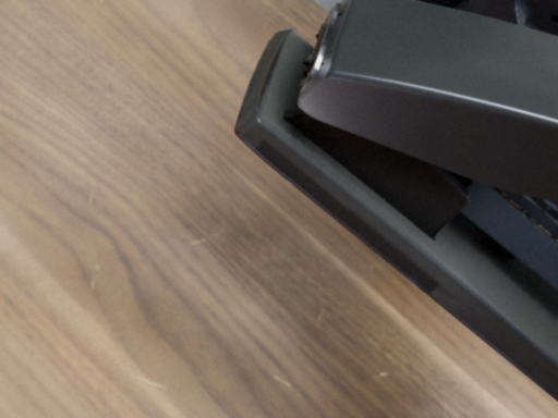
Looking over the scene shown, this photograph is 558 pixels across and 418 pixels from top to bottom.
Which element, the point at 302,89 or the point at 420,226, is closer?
the point at 302,89

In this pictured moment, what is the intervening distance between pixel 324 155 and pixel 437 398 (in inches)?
9.48

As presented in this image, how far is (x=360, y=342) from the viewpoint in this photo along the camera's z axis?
1.621 ft

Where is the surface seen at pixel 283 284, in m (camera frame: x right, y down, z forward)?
(0.002, 0.036, 0.510)

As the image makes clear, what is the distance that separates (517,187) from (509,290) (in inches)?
2.10

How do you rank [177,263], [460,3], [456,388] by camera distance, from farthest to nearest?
[177,263] > [456,388] > [460,3]

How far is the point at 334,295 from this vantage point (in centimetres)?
50.7

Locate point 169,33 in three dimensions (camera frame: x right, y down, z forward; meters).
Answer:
(-0.061, -0.098, 0.590)

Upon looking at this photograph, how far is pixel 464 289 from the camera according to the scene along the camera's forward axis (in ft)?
0.942

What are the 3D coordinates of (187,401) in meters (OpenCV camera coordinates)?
(-0.041, 0.088, 0.482)

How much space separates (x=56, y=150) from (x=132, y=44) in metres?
0.078

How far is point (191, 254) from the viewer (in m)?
0.520

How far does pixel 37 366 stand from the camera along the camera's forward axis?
49.3 centimetres

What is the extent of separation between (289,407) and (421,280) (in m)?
0.208

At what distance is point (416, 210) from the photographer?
277mm

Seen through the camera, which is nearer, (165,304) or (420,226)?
(420,226)

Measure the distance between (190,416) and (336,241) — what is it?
112 millimetres

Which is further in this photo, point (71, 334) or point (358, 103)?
point (71, 334)

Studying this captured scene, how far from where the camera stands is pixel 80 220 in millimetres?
531

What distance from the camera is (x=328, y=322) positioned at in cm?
50.0

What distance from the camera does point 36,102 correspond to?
1.866ft

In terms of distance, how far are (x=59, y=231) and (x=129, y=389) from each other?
0.305 ft

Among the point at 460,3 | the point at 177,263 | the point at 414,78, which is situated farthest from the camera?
the point at 177,263
